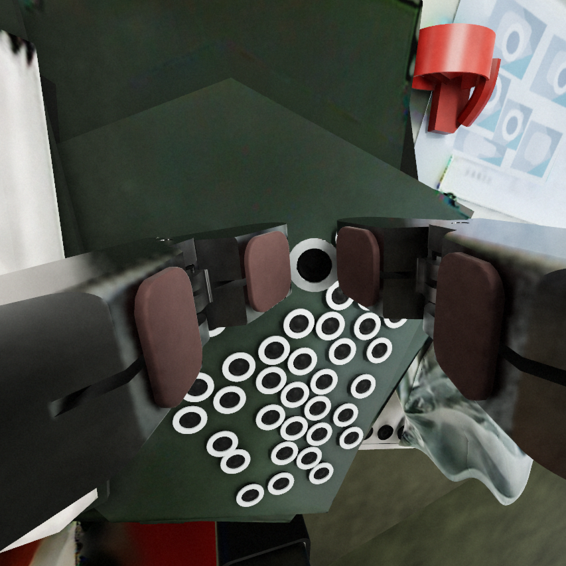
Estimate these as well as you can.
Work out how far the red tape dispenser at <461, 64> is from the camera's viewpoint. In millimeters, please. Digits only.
236

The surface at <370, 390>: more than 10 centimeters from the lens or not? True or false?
true

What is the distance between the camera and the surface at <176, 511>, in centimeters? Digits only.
29.0

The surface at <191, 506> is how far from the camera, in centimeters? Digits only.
29.2

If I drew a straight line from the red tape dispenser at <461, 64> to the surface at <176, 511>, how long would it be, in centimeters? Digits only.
46.2

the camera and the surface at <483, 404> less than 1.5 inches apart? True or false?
false

